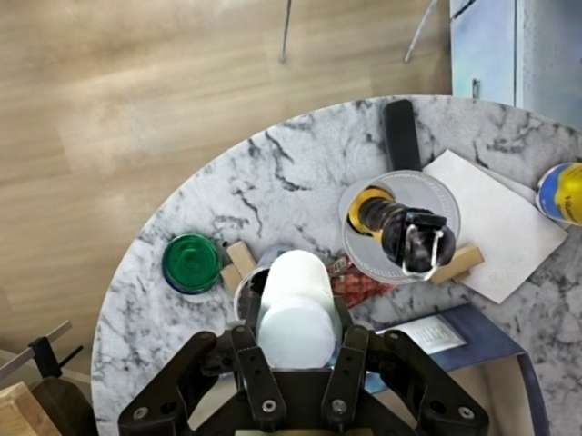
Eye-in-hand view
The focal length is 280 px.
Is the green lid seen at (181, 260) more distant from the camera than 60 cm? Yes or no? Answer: No
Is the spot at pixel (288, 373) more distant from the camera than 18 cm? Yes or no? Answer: No
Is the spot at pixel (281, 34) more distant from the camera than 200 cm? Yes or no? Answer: No
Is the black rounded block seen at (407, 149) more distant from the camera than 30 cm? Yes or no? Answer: Yes
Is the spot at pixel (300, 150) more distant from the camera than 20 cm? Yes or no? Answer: Yes
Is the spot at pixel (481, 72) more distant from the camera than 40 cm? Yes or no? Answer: Yes
